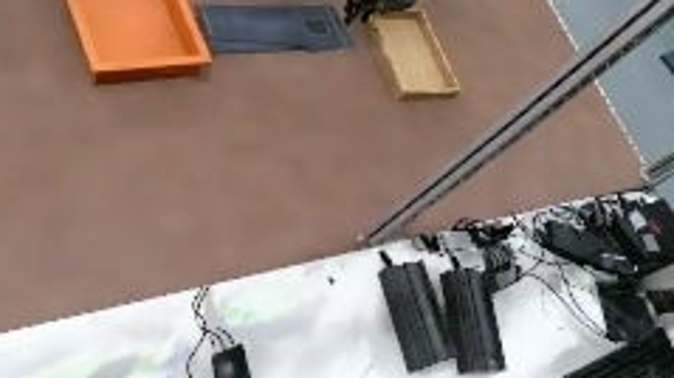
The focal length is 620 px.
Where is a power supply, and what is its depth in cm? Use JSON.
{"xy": [472, 320], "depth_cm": 147.1}
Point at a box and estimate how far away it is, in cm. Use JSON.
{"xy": [415, 63], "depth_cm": 184.3}
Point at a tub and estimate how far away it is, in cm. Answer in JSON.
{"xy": [150, 29], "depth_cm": 151.8}
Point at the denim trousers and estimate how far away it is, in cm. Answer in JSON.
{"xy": [317, 29], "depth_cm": 173.6}
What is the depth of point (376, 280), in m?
1.474
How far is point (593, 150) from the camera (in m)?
2.003
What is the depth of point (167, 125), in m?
1.425
